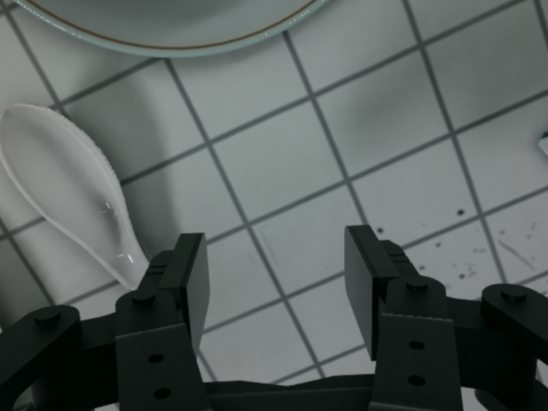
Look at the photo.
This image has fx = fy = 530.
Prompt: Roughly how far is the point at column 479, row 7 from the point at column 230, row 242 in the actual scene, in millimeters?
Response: about 140 millimeters

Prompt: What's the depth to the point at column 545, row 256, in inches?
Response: about 9.6 inches

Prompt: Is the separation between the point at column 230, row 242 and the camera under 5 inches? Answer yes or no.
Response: no

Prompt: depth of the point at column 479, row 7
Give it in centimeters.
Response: about 20.6 centimeters

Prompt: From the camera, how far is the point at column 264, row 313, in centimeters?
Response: about 24.6 centimeters

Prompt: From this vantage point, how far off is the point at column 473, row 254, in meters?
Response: about 0.241 meters

